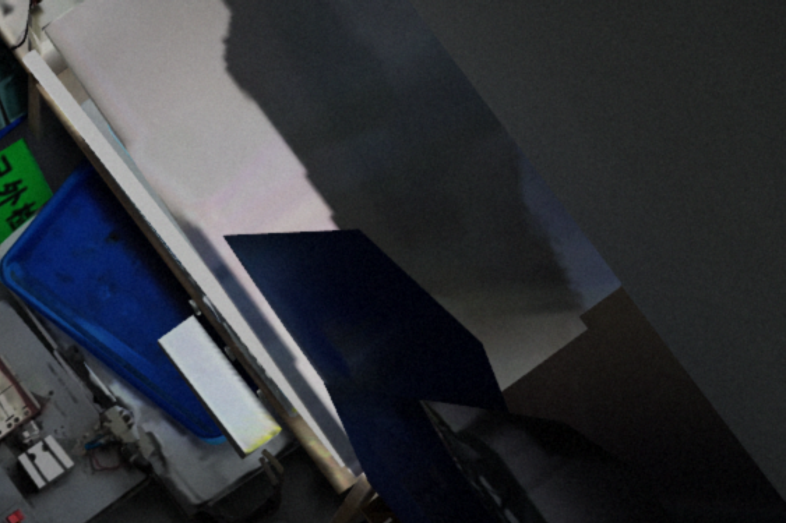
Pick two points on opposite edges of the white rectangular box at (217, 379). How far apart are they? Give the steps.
Real span ≈ 16.3 cm
Edge pixels: (178, 325), (265, 444)
Span in pixels = √((265 − 178)² + (444 − 325)²) = 147 px
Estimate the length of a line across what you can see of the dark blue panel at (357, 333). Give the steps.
Real span ≈ 14.3 cm
Edge pixels: (318, 376), (410, 277)
Span in pixels = √((410 − 318)² + (376 − 277)²) = 135 px
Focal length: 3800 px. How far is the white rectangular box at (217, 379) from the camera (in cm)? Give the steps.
Distance from the camera = focal length × real span ÷ span in pixels = 3800 × 16.3 ÷ 147 = 421.4 cm
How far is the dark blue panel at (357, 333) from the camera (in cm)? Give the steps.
Distance from the camera = focal length × real span ÷ span in pixels = 3800 × 14.3 ÷ 135 = 402.5 cm
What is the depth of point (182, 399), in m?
4.48
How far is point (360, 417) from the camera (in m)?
3.98
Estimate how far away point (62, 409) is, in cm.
447.1
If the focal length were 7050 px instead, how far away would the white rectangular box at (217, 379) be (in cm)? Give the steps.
Distance from the camera = focal length × real span ÷ span in pixels = 7050 × 16.3 ÷ 147 = 781.7 cm
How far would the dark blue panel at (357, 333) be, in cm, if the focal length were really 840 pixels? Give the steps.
Distance from the camera = focal length × real span ÷ span in pixels = 840 × 14.3 ÷ 135 = 89.0 cm
